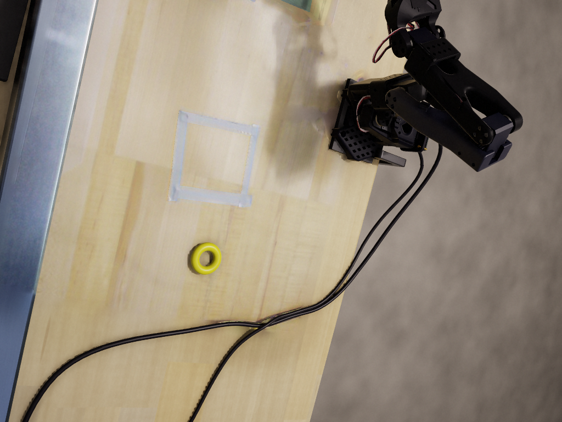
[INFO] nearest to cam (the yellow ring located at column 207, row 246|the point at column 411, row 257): The yellow ring located at column 207, row 246
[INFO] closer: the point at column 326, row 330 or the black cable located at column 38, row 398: The black cable located at column 38, row 398
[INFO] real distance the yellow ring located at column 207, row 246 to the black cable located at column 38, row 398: 24.3 cm
